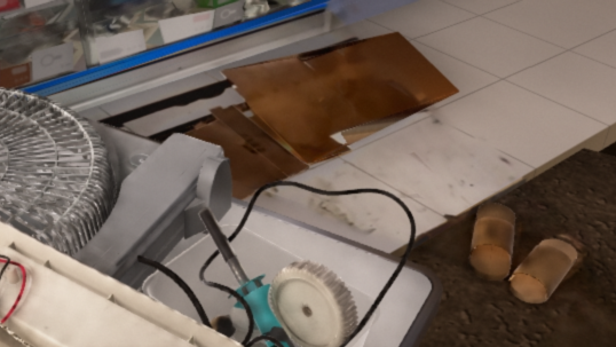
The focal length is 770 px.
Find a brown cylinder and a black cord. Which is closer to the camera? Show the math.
Brown cylinder: pixel (549, 273), depth ≈ 175.4 cm
Black cord: pixel (219, 325), depth ≈ 65.6 cm
Comparison: 65.6 < 175.4
Closer: black cord
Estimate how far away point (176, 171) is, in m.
0.764
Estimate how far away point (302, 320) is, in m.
0.669
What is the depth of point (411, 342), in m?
0.699
